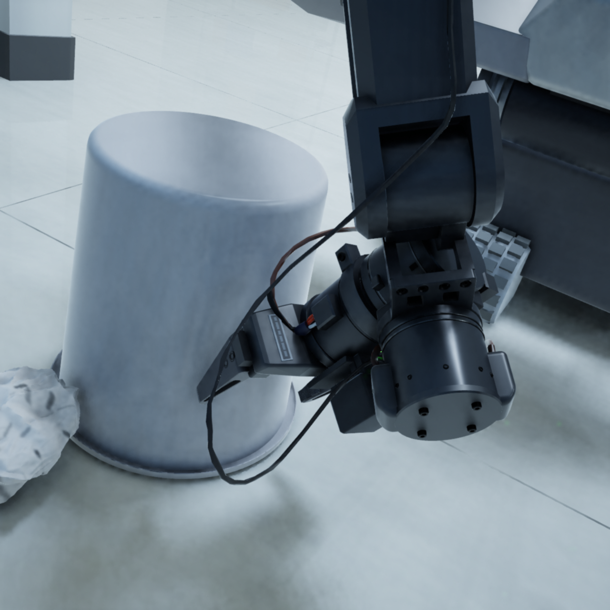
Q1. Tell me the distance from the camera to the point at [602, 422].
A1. That's 0.743m.

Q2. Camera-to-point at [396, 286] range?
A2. The camera is 0.340m from the point at [396, 286].

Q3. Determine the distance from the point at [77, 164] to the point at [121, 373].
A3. Estimated: 0.620m.

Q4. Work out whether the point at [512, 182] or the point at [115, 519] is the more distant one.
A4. The point at [512, 182].

